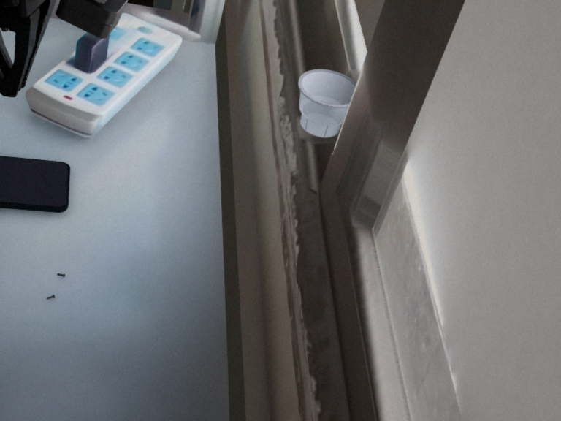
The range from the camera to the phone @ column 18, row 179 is 100.0 cm.
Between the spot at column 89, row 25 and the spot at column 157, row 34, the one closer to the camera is the spot at column 89, row 25.
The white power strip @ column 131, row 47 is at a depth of 118.8 cm.
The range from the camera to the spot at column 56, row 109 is 106.9 cm.
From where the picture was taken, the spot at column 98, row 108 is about 108.1 cm away.
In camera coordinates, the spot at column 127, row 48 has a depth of 118.5 cm.
